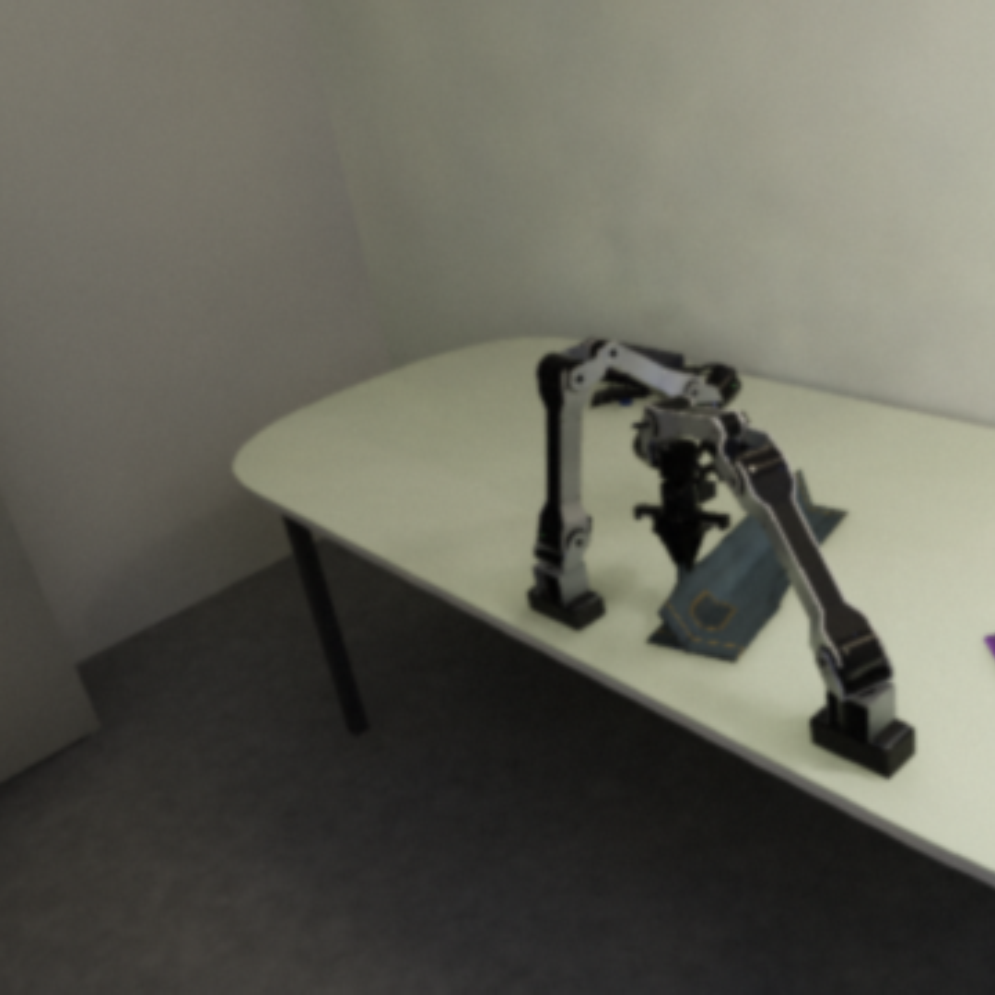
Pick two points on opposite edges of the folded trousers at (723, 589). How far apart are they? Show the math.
Real size ≈ 17.3 cm
Opposite edges: (677, 569), (776, 612)
Apparent size = √((776 − 677)² + (612 − 569)²) = 108 px
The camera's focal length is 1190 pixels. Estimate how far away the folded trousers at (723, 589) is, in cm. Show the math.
Distance from the camera = focal length × real size / apparent size = 1190 × 17.3 / 108 = 190.6 cm
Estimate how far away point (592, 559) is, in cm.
209.6
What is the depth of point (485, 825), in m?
2.63
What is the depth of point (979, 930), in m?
2.20
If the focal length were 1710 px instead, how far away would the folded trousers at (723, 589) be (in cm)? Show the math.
Distance from the camera = focal length × real size / apparent size = 1710 × 17.3 / 108 = 273.9 cm
